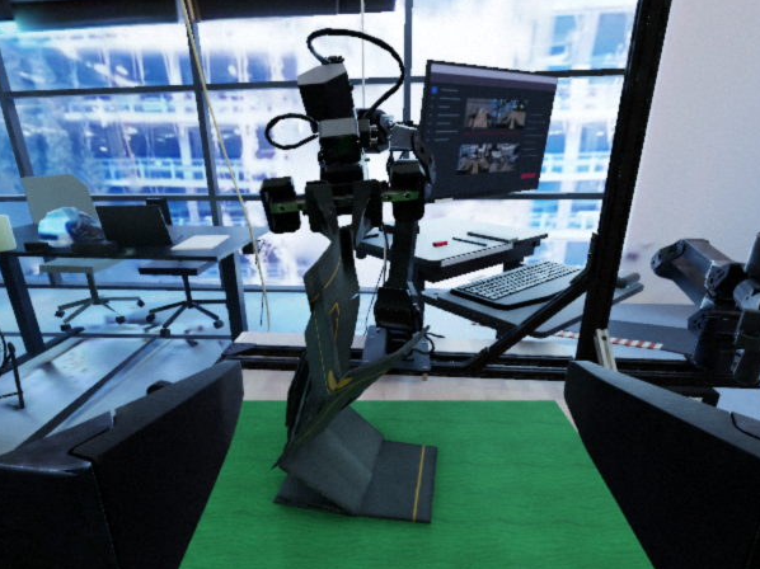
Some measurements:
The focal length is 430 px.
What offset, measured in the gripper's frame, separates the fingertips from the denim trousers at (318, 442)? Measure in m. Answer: Left: 0.058 m, down: 0.234 m, forward: 0.294 m
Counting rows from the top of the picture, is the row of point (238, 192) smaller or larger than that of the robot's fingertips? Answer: Smaller
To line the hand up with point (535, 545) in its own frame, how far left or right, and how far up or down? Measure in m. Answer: Right: 0.149 m, down: 0.284 m
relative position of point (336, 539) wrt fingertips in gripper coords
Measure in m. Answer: Left: 0.035 m, down: 0.287 m, forward: 0.220 m
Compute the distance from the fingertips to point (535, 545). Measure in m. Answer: 0.385 m
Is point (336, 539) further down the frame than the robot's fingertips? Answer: Yes
